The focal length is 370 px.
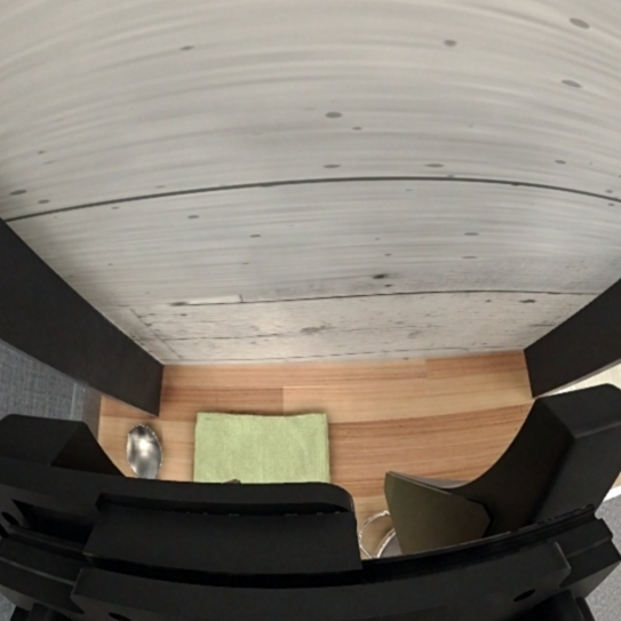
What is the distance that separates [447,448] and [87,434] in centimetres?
28.4

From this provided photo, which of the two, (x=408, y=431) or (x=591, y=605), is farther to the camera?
(x=591, y=605)

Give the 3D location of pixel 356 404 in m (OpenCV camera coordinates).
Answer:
(0.037, 0.075, 0.290)

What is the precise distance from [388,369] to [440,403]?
0.053m

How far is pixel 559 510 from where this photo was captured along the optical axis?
0.158 ft

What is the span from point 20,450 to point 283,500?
0.132 feet

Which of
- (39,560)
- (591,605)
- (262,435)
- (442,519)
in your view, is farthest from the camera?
(591,605)

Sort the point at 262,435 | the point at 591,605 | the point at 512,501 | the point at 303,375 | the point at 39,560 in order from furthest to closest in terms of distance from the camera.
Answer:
the point at 591,605 > the point at 303,375 > the point at 262,435 > the point at 512,501 > the point at 39,560

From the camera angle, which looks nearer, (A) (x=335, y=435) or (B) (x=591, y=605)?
(A) (x=335, y=435)

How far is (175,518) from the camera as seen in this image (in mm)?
34

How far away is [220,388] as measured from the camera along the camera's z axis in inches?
11.62

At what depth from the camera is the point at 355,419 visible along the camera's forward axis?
0.285 metres

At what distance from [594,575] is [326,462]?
250 mm

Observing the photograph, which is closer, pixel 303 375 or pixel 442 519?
pixel 442 519

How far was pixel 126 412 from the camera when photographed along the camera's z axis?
28.5cm

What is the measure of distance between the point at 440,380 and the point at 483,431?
5.9 centimetres

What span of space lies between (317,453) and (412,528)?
16.2 centimetres

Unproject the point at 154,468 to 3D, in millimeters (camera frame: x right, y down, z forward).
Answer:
(-125, 128, 263)

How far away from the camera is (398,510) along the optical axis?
124 mm

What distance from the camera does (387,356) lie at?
12.06 inches

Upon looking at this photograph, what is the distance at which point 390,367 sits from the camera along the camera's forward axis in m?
0.302

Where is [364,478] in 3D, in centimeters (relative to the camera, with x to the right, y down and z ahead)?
(4.2, 13.0, 26.6)

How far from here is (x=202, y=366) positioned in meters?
0.303
